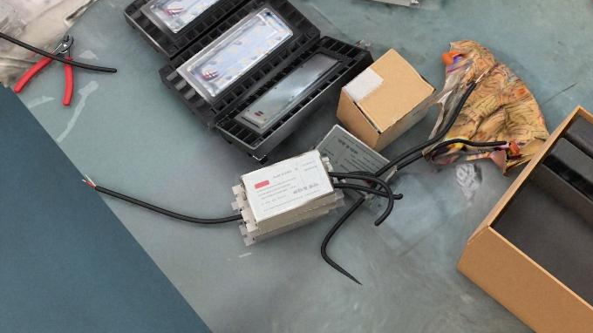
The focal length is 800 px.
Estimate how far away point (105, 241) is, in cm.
208.1
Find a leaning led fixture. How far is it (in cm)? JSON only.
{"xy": [295, 107], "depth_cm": 124.7}
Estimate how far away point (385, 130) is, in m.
1.221
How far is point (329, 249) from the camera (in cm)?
123.8
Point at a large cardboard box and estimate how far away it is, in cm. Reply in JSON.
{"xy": [548, 257], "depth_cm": 109.2}
